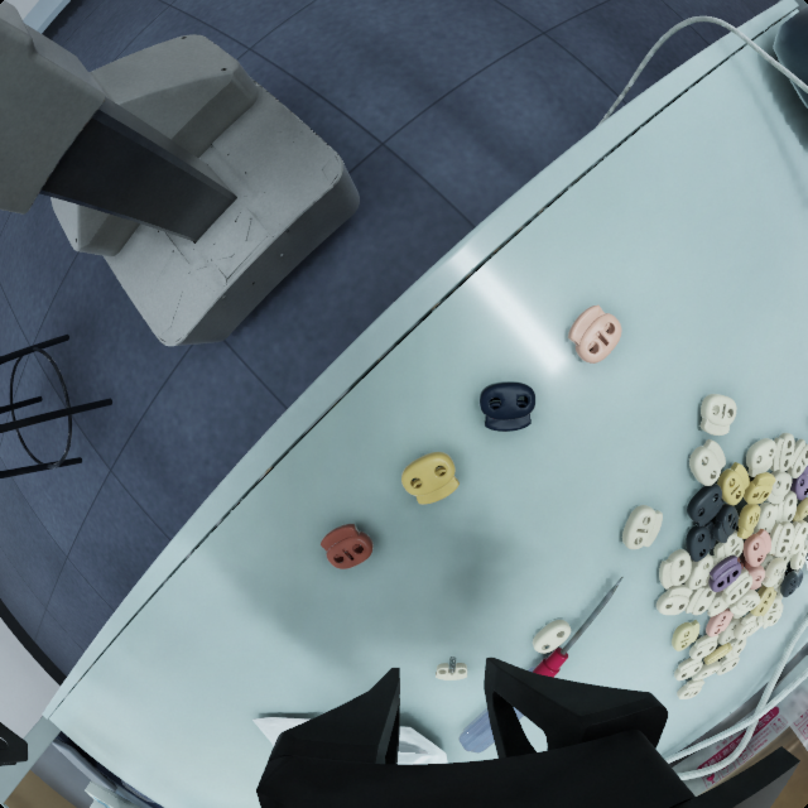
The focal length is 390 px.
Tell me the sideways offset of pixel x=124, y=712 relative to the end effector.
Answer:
25.4 cm to the left
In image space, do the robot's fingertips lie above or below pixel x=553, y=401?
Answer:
Below
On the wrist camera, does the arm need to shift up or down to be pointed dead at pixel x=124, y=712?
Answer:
Down
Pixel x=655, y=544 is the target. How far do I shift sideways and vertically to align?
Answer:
9.9 cm to the right; 3.8 cm up
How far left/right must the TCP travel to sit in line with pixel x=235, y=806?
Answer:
18.9 cm to the left
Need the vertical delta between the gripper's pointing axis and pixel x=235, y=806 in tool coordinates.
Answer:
30.9 cm down
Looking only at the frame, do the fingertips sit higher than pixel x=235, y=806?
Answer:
Yes
